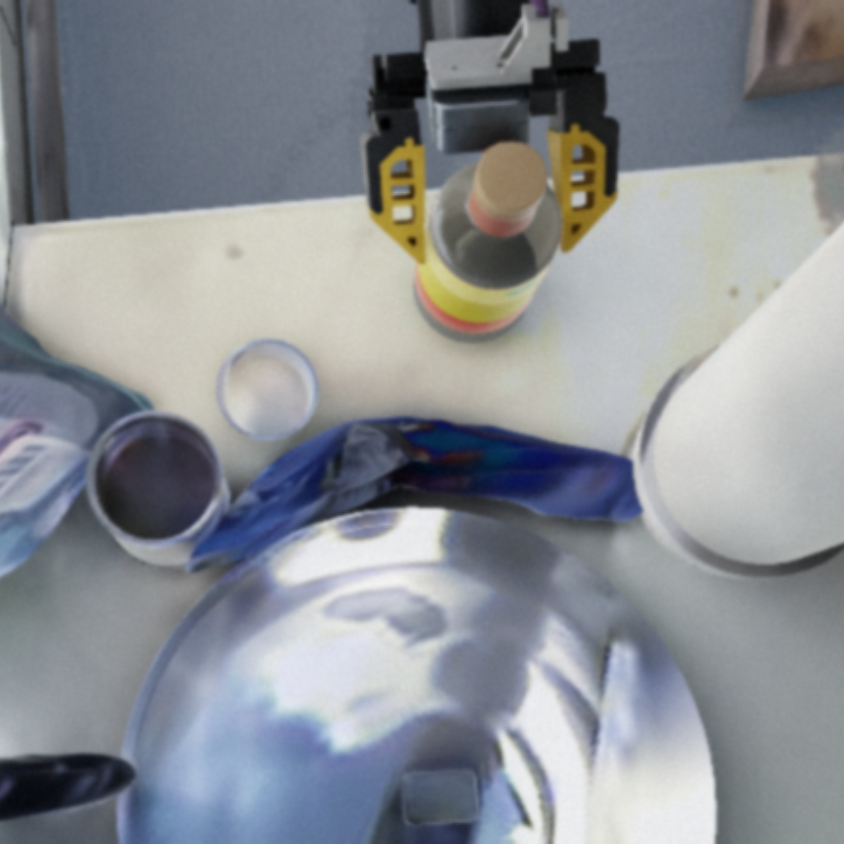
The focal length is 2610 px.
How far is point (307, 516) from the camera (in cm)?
128.3
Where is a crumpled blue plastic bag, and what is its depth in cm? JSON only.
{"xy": [438, 458], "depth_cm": 130.2}
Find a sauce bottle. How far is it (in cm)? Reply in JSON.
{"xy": [483, 262], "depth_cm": 118.5}
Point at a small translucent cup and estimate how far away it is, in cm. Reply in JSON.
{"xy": [260, 397], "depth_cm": 133.9}
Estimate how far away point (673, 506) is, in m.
1.22
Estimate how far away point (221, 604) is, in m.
1.28
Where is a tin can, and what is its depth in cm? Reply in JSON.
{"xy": [168, 460], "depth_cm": 128.6}
